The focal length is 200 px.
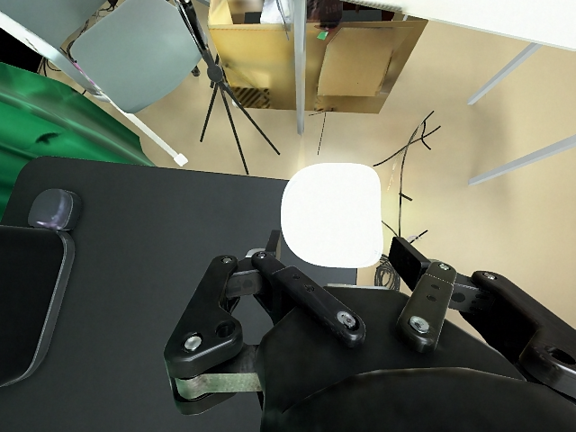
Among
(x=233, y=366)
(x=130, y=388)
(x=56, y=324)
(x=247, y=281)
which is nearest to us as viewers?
(x=233, y=366)

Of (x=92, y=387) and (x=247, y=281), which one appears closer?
(x=247, y=281)

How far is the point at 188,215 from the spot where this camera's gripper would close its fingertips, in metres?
0.31

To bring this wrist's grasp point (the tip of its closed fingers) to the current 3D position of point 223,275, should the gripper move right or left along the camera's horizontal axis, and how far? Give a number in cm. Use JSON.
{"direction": "left", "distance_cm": 6.8}

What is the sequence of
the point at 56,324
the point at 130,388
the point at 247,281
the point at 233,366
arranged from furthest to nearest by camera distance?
1. the point at 56,324
2. the point at 130,388
3. the point at 247,281
4. the point at 233,366

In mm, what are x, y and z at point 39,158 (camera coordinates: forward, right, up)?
(412, -517, 119)

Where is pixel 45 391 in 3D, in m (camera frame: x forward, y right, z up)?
(0.332, -0.406, -0.293)

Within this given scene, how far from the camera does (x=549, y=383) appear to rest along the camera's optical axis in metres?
0.06

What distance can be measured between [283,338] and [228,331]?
20 millimetres

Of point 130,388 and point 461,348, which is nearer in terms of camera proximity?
point 461,348

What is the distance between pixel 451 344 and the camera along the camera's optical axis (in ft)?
0.22

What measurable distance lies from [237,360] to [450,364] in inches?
2.63

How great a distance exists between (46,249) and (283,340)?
0.48m

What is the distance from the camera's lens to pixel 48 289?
338 mm

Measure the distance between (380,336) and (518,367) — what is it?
1.84 inches

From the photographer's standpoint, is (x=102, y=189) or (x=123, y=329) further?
(x=102, y=189)

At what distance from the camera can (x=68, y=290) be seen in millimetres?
361

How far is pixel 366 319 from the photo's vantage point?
76mm

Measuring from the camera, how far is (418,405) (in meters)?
0.03

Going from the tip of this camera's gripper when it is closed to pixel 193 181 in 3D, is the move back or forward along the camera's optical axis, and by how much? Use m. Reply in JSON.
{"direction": "forward", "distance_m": 0.221}

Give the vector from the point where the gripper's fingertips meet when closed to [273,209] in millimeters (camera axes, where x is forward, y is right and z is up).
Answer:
(204, -65, 30)

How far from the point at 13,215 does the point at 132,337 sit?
35.0 cm

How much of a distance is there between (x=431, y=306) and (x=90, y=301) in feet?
1.67

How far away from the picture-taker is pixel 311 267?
351mm

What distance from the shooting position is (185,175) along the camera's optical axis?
0.39 meters

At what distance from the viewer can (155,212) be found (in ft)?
1.25

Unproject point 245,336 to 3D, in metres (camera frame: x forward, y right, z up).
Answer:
(0.335, -0.072, -0.203)
